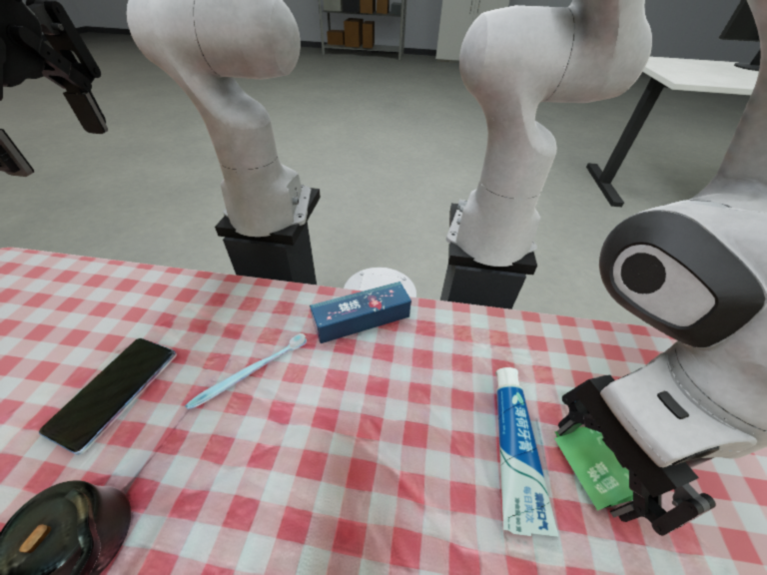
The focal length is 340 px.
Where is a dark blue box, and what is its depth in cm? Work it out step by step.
Location: (393, 304)
Opposite edges: (313, 324), (409, 297)
Size in pixels = sqrt((409 - 313)^2 + (324 - 297)^2) = 100 px
Actual size ≈ 16.1 cm
Distance = focal length * actual size / size in pixels = 340 * 16.1 / 100 = 54.7 cm
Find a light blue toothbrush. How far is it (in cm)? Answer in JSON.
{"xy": [246, 371], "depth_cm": 49.0}
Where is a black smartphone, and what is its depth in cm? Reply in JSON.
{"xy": [86, 429], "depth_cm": 42.5}
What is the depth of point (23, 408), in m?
0.450
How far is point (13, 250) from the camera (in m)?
0.676
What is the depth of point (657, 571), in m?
0.351
